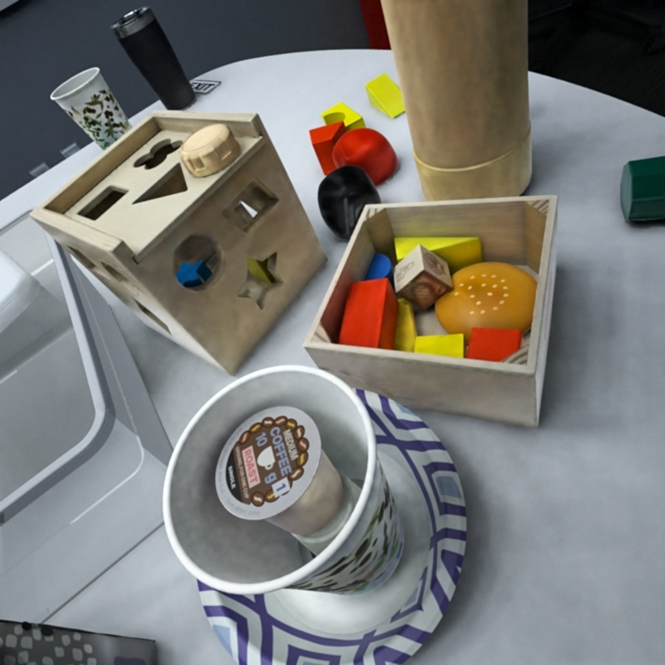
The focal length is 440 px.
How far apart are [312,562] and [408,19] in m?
0.303

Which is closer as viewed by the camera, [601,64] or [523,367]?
[523,367]

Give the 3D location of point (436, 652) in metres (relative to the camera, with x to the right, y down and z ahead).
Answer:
(0.050, 0.153, 0.211)

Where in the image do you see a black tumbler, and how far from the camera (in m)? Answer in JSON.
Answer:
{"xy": [150, 46], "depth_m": 0.707}

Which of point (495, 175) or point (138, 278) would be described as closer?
point (138, 278)

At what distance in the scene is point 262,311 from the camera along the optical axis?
1.195ft

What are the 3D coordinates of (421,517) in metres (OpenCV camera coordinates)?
(0.050, 0.103, 0.247)

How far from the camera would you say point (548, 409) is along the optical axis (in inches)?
10.30

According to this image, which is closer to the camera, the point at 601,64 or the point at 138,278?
the point at 138,278

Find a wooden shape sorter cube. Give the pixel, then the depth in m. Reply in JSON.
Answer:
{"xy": [99, 215], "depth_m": 0.367}

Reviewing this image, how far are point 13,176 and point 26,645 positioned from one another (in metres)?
1.834

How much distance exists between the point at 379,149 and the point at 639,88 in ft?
5.164

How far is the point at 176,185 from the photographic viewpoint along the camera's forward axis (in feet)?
1.346

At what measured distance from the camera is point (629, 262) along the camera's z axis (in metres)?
0.302

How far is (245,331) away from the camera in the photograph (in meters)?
0.358

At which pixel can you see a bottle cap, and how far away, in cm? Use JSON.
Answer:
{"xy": [204, 145], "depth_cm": 29.1}

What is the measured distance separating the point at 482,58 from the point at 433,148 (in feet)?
0.228

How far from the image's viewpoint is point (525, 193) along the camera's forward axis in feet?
1.232

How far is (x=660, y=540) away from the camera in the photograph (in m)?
0.208

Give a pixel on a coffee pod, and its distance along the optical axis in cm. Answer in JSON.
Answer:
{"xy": [281, 452], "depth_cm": 18.7}

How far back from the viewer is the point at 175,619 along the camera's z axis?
0.262m
